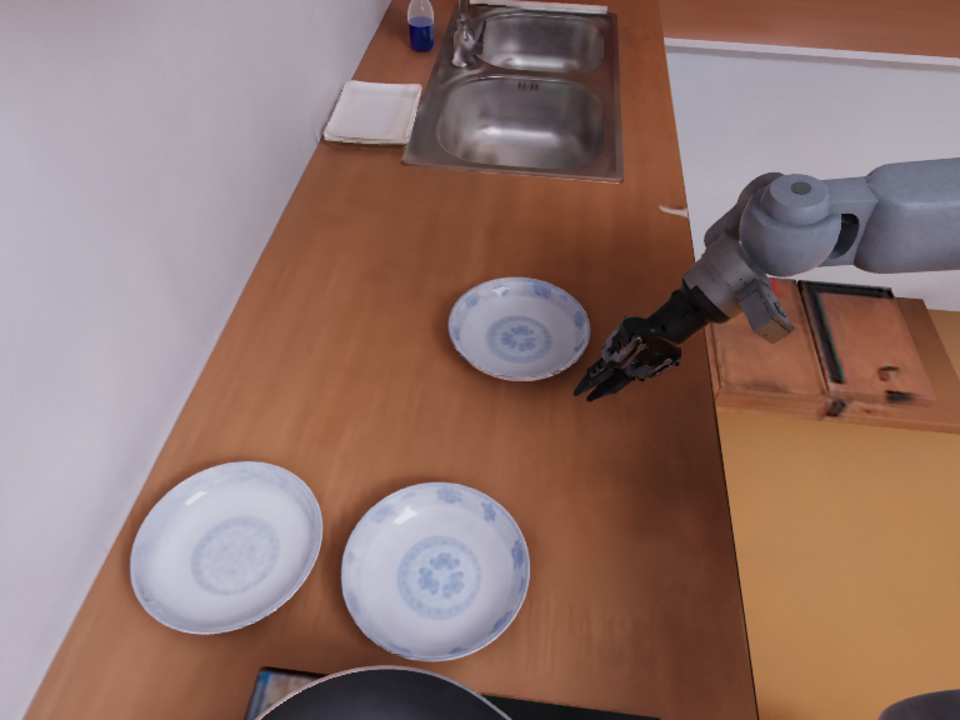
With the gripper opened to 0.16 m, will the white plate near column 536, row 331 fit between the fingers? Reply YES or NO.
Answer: NO
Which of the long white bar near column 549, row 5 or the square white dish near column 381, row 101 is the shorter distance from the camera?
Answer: It looks like the square white dish is nearer.
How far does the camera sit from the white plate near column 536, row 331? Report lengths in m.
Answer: It's roughly 1.0 m from the lens.
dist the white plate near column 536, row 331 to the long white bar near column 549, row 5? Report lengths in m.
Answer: Around 1.2 m.
